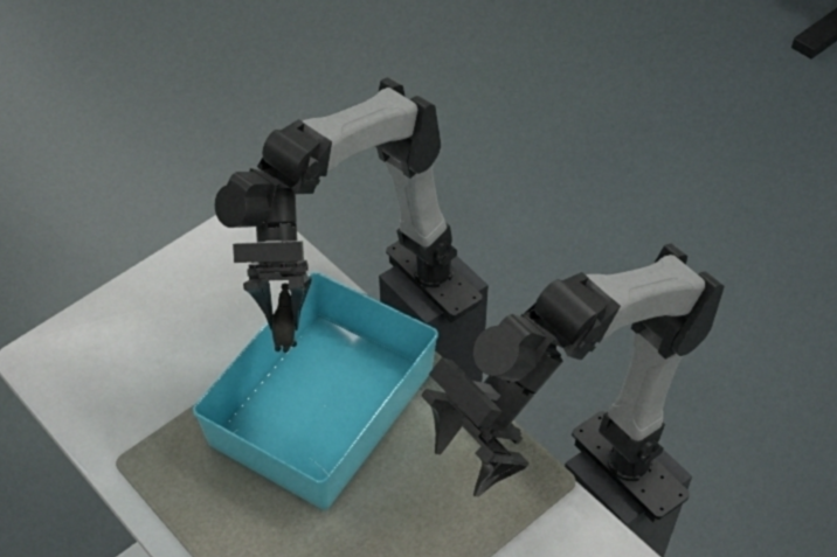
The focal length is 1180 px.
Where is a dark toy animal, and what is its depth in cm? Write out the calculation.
Position in the image: (286, 326)
Edges: (280, 293), (285, 352)
Apparent size = √((285 - 280)² + (352 - 293)²) = 59 px
True size ≈ 9.0 cm
Depth = focal length · true size / apparent size = 1180 · 9.0 / 59 = 180.0 cm
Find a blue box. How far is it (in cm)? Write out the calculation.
Position in the image: (301, 446)
Edges: (252, 469), (378, 302)
Apparent size = √((378 - 252)² + (469 - 302)²) = 209 px
True size ≈ 32.9 cm
Depth = focal length · true size / apparent size = 1180 · 32.9 / 209 = 185.8 cm
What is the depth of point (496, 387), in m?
1.390
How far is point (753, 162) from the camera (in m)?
3.074
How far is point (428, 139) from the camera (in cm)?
174.9
